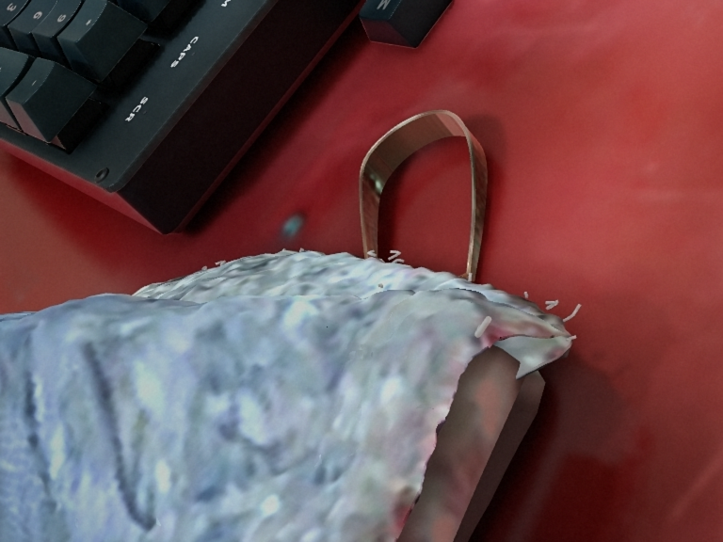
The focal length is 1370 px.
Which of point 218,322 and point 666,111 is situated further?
point 666,111

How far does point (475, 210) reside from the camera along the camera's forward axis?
26.2 centimetres

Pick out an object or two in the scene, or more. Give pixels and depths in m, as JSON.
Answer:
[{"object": "curved metallic band", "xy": [388, 154], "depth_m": 0.289}]

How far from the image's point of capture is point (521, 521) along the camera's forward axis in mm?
217

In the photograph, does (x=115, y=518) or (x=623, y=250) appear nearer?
(x=115, y=518)

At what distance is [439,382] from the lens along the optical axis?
203 mm

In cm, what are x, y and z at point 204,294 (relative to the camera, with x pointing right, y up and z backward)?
(-3.0, -0.4, -26.6)

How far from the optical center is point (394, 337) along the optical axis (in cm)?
21.1

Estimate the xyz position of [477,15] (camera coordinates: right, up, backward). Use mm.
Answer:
(26, 57, -308)

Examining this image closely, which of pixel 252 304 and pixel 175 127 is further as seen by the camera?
pixel 175 127

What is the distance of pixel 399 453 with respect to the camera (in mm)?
200

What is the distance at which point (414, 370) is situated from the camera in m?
0.205

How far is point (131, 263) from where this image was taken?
0.332 m

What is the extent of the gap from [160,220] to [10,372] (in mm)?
97

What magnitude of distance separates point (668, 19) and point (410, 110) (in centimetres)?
6.1

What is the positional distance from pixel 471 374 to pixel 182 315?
5.1 cm

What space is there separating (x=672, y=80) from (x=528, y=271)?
46 millimetres

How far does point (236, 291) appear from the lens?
263 mm
